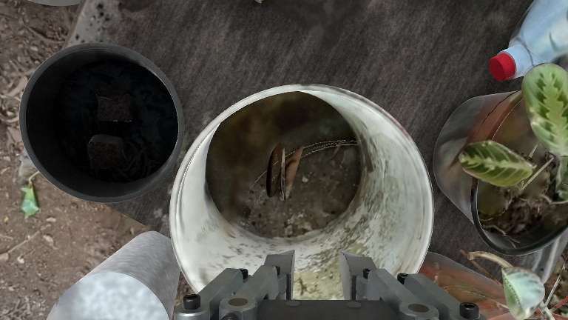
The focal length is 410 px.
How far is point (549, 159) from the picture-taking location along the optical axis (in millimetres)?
442

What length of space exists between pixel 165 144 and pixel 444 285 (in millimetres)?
317

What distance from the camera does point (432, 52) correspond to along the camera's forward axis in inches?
18.82

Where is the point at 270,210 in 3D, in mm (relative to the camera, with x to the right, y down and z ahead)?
(-16, 58, 477)

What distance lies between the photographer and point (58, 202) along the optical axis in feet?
3.846

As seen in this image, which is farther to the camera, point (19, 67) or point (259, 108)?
point (19, 67)

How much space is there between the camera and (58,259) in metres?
1.202

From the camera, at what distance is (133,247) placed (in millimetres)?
1005

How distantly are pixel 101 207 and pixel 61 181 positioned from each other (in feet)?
2.814

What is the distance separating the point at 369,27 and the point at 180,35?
21.0cm

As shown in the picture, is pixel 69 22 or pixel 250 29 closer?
pixel 250 29

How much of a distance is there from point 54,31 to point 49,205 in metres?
0.476

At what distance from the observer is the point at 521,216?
45.1cm

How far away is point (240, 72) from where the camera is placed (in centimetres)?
46.2

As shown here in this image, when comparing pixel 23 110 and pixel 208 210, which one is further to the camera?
pixel 208 210

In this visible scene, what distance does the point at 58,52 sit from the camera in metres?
0.359

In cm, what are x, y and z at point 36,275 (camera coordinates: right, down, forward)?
(-71.8, 33.6, 120.3)
